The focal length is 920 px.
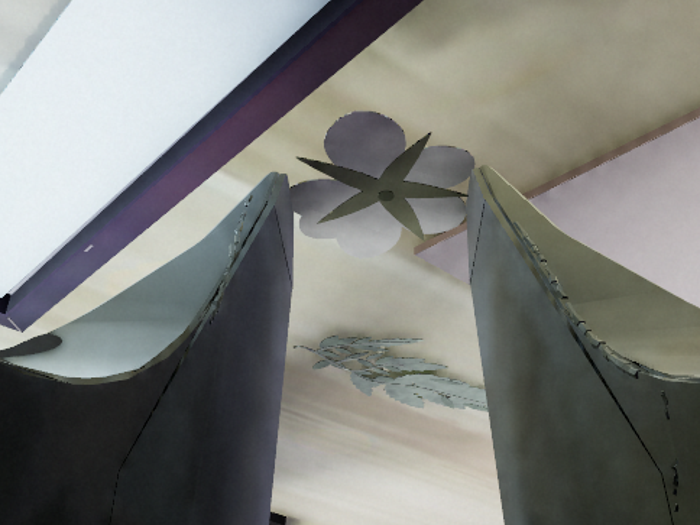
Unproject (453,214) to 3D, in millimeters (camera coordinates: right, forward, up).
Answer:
(17, 152, 8)

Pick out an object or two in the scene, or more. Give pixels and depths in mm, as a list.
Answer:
- pressed star flower (379, 207): 151 mm
- pressed fern leaf (457, 388): 329 mm
- white mat insert (208, 12): 153 mm

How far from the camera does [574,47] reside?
0.184m

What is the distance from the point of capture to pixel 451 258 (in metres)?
0.251

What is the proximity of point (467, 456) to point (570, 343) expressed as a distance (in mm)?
323

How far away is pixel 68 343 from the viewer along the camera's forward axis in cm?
7.8

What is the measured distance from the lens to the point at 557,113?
0.202 metres

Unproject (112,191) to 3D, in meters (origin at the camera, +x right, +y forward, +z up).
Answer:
(-0.053, 0.201, 0.016)

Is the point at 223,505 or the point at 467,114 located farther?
the point at 467,114

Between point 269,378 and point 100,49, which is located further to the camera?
point 100,49

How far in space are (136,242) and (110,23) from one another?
11.0cm

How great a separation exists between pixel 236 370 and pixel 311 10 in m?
0.073

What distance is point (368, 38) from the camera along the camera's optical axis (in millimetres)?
151

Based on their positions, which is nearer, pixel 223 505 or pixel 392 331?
pixel 223 505

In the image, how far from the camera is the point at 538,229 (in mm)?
110

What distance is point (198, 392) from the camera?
0.085 metres

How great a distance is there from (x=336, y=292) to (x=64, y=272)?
3.35 inches

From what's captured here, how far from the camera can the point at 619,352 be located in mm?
71
